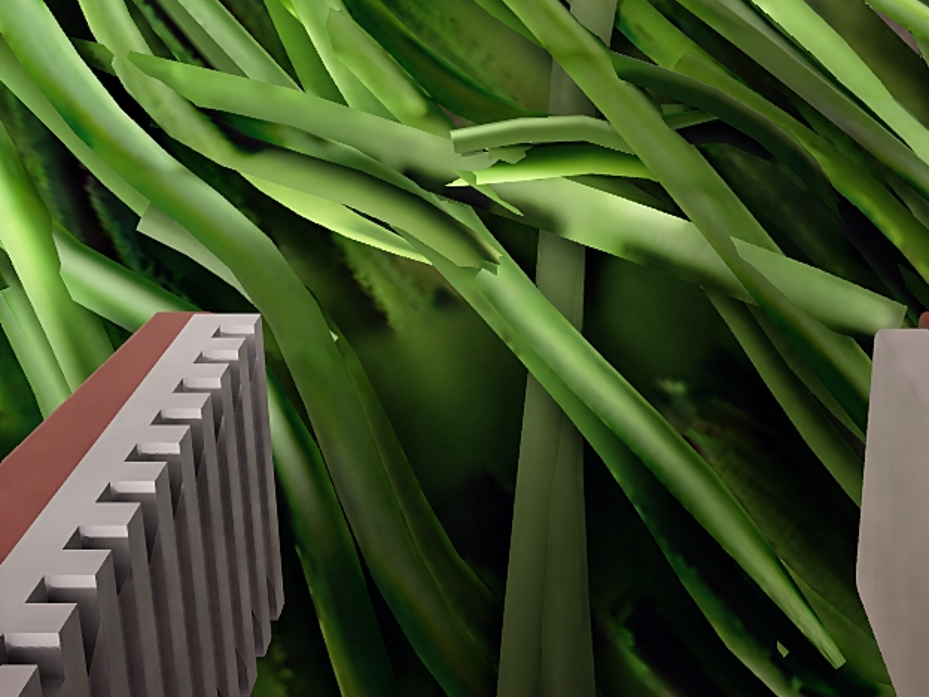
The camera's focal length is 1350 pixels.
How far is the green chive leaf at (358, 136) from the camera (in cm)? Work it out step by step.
Real span ≈ 6.9 cm
Edge pixels: (128, 56), (727, 265)
Apparent span = sqrt((727 - 128)^2 + (265 - 56)^2) = 634 px
Depth = focal length * real span / apparent span = 1350 * 6.9 / 634 = 14.7 cm
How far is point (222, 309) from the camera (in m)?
0.168
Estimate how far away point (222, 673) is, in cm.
7.3
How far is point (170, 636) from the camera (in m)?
0.063
